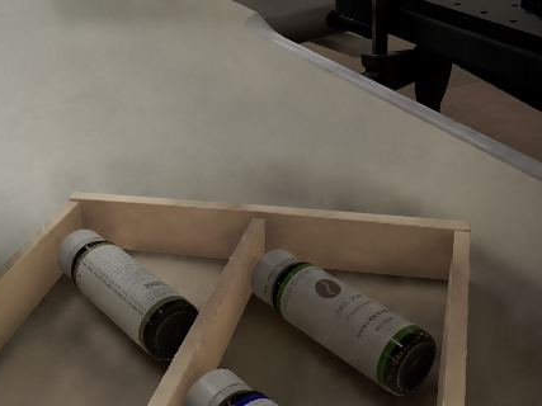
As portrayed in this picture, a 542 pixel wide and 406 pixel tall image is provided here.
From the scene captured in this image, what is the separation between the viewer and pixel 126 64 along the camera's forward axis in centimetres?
61.5

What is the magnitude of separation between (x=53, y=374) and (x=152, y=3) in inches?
23.04

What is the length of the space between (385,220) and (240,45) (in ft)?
1.200

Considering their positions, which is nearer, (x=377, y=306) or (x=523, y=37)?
(x=377, y=306)

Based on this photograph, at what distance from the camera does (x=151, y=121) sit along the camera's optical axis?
50.2 centimetres

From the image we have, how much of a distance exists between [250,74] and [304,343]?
1.068 ft

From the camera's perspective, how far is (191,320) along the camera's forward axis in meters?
0.280

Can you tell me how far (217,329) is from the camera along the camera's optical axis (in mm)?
272

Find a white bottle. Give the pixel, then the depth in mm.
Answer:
(105, 264), 299 mm

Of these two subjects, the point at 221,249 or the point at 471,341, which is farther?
the point at 221,249

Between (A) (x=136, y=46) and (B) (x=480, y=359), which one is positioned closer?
(B) (x=480, y=359)

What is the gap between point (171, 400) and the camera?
231 millimetres

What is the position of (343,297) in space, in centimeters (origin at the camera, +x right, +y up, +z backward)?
(2.6, -3.4, -27.0)

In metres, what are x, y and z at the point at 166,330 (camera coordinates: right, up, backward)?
(-0.038, -0.046, -0.275)

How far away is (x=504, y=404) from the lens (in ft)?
0.844

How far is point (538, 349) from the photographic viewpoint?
0.281 m

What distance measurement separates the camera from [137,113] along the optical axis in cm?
51.6

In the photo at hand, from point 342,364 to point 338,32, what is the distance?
167.0 cm
